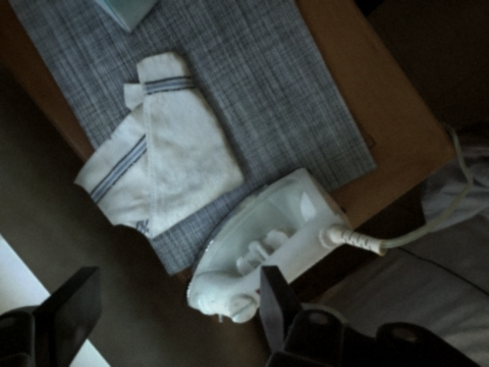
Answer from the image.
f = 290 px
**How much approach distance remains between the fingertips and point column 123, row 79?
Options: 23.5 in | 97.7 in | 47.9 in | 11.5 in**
11.5 in

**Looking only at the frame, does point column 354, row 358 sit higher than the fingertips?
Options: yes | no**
no

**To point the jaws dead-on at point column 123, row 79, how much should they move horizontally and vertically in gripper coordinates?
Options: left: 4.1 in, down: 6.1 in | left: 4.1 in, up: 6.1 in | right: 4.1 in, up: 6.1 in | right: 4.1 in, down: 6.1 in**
left: 4.1 in, up: 6.1 in

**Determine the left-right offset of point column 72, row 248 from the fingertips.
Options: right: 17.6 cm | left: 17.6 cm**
left: 17.6 cm

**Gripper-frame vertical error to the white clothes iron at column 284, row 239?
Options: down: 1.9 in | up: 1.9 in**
down: 1.9 in

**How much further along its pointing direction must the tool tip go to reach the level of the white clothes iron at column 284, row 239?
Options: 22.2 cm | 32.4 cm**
22.2 cm

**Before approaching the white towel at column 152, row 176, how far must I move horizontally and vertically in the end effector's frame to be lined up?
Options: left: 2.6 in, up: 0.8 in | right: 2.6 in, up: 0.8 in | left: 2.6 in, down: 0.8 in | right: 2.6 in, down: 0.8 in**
left: 2.6 in, up: 0.8 in

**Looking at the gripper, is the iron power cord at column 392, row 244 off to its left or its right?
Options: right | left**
right

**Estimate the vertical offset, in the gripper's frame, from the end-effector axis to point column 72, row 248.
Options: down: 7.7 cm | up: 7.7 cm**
down: 7.7 cm

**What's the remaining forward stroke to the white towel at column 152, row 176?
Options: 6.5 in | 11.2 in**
11.2 in

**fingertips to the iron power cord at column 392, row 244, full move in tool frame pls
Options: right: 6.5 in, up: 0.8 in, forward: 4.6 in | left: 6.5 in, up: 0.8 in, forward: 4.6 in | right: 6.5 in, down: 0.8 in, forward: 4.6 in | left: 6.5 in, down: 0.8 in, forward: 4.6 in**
right: 6.5 in, down: 0.8 in, forward: 4.6 in

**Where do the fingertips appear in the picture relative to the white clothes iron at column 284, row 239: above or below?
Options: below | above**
below

